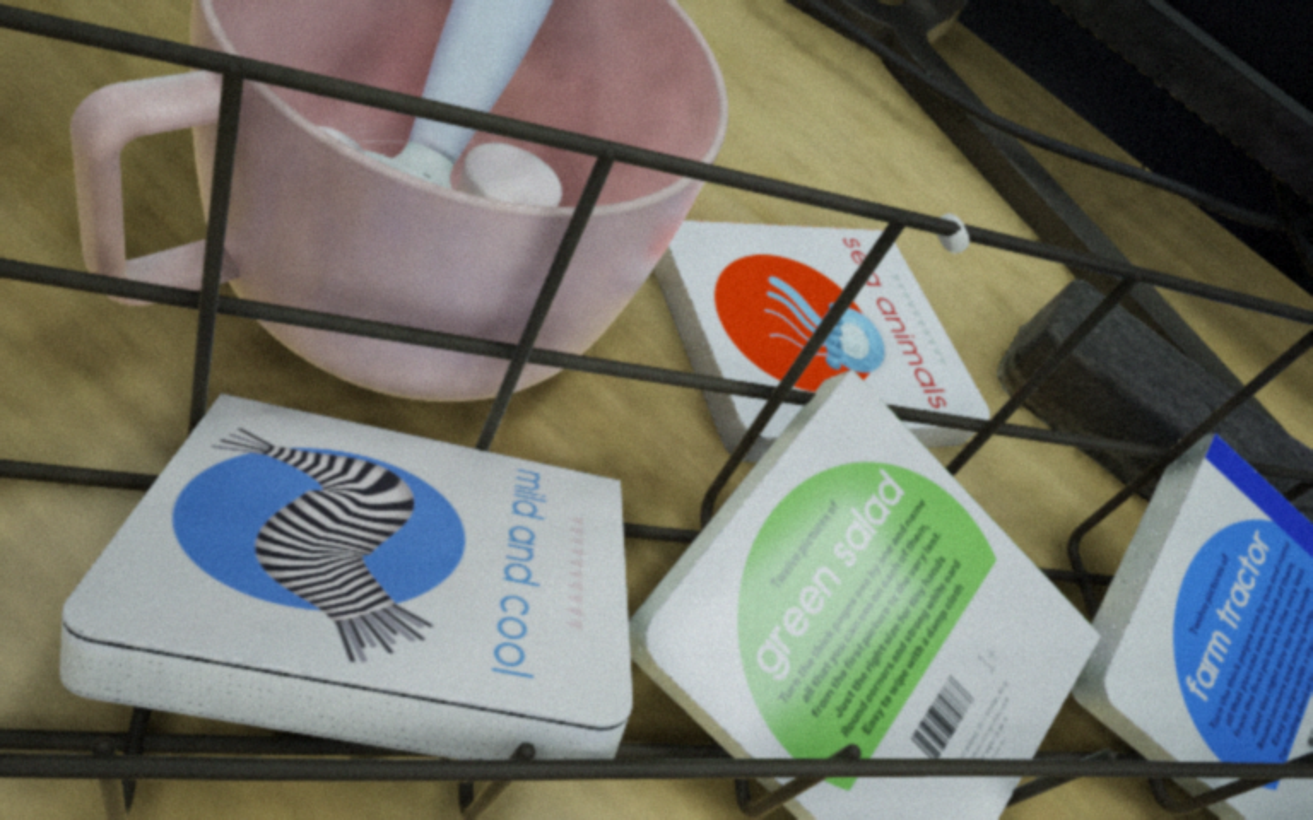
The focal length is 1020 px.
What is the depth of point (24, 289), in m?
0.256
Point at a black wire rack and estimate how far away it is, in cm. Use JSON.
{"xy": [48, 28], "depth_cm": 16.2}
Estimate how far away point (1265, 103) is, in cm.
41.1
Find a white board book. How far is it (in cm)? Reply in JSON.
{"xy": [525, 600], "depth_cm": 20.9}
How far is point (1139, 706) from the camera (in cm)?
27.4
